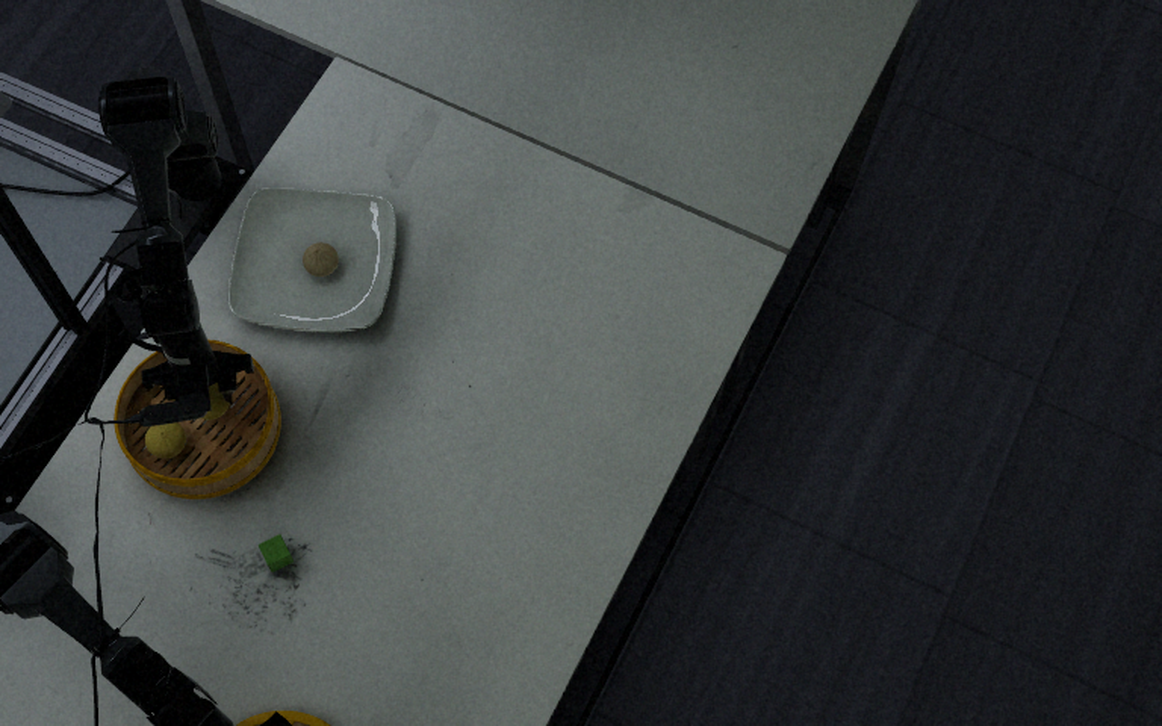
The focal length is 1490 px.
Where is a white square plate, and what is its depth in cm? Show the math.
Pixel: (366, 227)
Opposite edges: (234, 251), (392, 269)
Size in the image = √((392 − 234)² + (269 − 251)²) = 159 px
Physical size ≈ 23.6 cm
Depth = focal length × physical size / size in the image = 1490 × 23.6 / 159 = 221.2 cm
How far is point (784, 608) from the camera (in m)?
2.789
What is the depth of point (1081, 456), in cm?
293.3
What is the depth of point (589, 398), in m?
2.141
